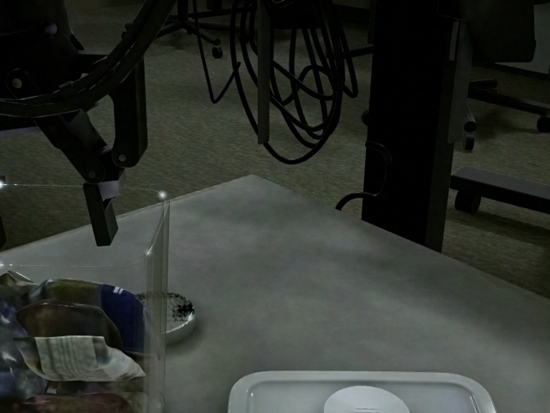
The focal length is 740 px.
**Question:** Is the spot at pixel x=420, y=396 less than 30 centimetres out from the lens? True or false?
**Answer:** false

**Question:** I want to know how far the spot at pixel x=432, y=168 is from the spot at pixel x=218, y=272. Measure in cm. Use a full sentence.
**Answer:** The distance separating the spot at pixel x=432, y=168 and the spot at pixel x=218, y=272 is roughly 32.5 centimetres.

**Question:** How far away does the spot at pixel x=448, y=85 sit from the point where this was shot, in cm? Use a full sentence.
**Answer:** The distance from the camera to the spot at pixel x=448, y=85 is 84.2 centimetres.

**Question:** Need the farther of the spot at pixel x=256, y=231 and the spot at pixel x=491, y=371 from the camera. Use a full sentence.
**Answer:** In this photo, of the spot at pixel x=256, y=231 and the spot at pixel x=491, y=371, the more distant one is the spot at pixel x=256, y=231.

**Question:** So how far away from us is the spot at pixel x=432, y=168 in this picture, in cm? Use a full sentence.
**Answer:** The spot at pixel x=432, y=168 appears at a camera distance of 86.6 centimetres.

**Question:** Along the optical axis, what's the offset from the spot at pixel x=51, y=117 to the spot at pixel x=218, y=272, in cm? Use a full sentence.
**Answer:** The spot at pixel x=218, y=272 is farther from the camera than the spot at pixel x=51, y=117 by 28.9 centimetres.

